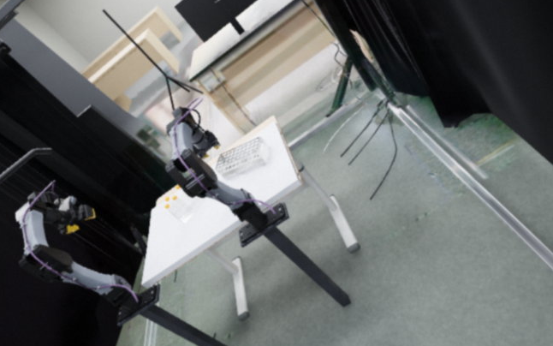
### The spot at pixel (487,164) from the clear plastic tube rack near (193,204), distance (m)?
About 1.39 m, straight-line.

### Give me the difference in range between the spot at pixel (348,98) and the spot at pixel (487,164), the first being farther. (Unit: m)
1.07 m farther.

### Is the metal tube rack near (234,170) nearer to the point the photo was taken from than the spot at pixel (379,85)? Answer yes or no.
yes

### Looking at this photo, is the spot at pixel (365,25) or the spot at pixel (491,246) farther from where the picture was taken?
The spot at pixel (365,25).

